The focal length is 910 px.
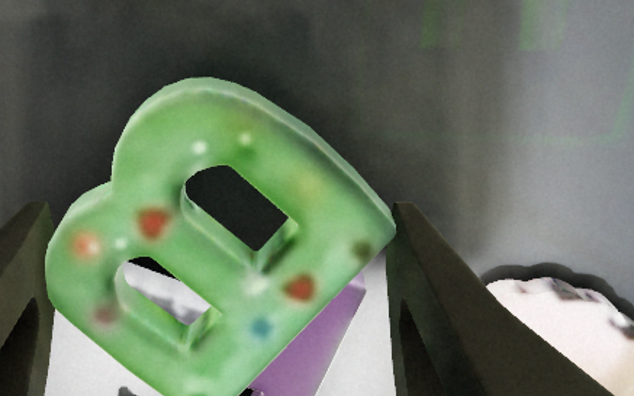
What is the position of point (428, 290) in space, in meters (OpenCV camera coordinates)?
(0.014, 0.011, 0.114)

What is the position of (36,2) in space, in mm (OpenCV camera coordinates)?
(-50, -35, 160)

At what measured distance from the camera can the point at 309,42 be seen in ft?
0.545

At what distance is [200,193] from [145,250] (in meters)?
0.040

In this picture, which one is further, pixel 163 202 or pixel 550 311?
pixel 550 311

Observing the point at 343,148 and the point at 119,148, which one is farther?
the point at 343,148

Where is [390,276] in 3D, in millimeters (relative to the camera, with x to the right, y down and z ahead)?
(11, 12, 143)

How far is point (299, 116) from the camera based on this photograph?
17.0cm

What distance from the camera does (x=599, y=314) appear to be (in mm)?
180

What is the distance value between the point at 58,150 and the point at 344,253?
6.4 centimetres

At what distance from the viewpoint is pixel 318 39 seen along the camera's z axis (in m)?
0.166

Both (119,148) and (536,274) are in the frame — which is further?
(536,274)

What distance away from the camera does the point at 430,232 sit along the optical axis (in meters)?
0.128

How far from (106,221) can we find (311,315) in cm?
3.4

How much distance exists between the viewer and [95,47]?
16.3 centimetres

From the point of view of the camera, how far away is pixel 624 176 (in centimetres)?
17.9

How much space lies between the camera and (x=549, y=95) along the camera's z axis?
0.173 meters

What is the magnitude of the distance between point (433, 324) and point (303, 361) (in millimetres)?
67

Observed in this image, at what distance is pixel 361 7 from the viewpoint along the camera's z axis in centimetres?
16.5

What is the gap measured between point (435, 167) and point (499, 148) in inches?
0.49
